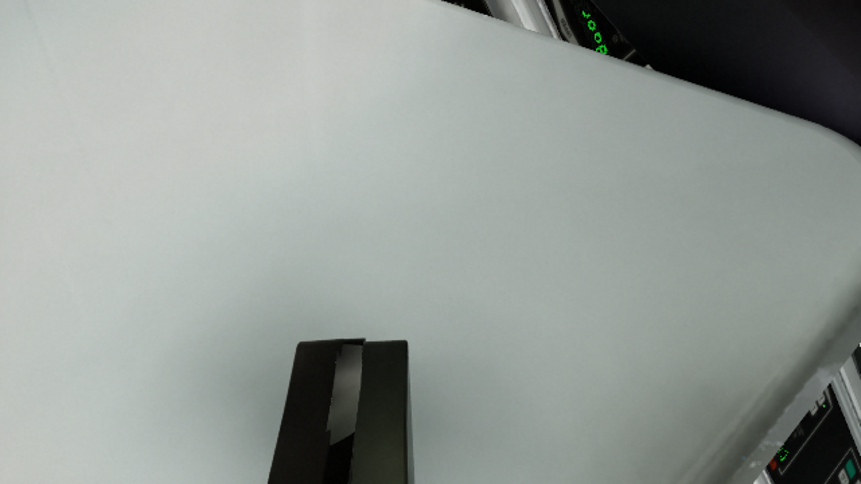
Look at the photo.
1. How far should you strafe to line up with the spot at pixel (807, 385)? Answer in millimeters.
To line the gripper up with the spot at pixel (807, 385), it needs to move 61mm right.
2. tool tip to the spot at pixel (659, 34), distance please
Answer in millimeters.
Distance from the fingertips to the spot at pixel (659, 34): 120mm.
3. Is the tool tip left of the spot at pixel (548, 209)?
Yes
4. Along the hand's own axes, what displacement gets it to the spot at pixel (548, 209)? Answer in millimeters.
The hand-frame displacement from the fingertips to the spot at pixel (548, 209) is 27mm right, 14mm down and 71mm forward.
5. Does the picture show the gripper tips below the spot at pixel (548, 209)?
Yes.
